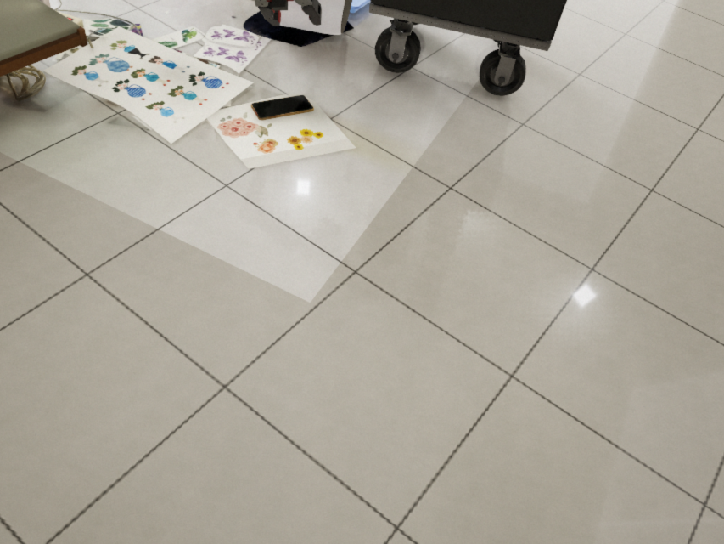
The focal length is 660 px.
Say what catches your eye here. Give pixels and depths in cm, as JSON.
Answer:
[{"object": "butterfly decal sheet", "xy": [229, 55], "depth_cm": 203.6}, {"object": "coiled beige cord", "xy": [25, 88], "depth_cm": 177.9}, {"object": "floral print sheet", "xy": [253, 146], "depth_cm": 175.6}, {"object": "black phone", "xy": [264, 110], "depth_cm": 185.2}]

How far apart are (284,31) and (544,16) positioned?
0.841 metres

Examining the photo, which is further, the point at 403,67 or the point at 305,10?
the point at 403,67

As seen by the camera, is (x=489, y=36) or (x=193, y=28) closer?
(x=489, y=36)

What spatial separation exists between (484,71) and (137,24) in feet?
3.618

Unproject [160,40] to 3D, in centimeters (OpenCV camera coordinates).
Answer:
(-62.6, -72.1, 204.6)

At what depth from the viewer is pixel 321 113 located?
6.216ft

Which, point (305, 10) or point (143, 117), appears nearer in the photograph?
point (143, 117)

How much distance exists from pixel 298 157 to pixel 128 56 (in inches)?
26.18

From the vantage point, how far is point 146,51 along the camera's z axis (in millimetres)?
1993

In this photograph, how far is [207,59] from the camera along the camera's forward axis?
78.84 inches

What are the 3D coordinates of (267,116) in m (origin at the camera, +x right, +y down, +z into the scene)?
(-0.263, -0.435, 1.838)

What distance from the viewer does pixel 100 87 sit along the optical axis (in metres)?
1.844

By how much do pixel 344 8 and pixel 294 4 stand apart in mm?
153

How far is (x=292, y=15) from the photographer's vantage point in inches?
81.91

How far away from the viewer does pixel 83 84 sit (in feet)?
6.053

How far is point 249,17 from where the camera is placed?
86.99 inches

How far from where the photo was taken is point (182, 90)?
1.886 metres
